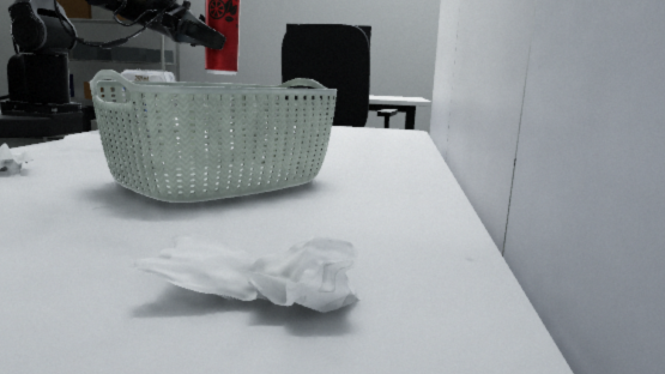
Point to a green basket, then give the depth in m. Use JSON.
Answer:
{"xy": [302, 158], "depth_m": 0.459}

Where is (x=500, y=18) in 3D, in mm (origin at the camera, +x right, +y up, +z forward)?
(132, 132, 390)

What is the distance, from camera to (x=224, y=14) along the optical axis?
798 millimetres

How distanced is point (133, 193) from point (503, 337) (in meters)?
0.336

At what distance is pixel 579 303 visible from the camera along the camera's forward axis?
0.660 ft

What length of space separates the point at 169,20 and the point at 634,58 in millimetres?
722

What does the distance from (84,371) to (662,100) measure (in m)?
0.212

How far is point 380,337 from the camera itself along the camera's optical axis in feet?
0.681

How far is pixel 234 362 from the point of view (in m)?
0.184

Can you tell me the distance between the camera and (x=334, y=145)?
0.793 m

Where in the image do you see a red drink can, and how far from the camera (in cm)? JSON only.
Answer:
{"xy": [228, 16], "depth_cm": 80.0}

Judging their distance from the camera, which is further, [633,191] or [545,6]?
[545,6]

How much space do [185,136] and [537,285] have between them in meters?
0.262

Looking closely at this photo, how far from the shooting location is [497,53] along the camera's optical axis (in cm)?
39.0

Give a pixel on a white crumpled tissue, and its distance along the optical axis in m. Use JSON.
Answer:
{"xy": [213, 270], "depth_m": 0.232}

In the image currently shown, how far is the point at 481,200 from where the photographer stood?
0.415 m

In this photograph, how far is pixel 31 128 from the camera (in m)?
0.822

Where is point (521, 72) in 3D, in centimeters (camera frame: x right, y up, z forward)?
(12.0, 7.3, 31.4)

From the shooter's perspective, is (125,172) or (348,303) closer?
(348,303)

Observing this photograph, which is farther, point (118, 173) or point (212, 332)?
point (118, 173)
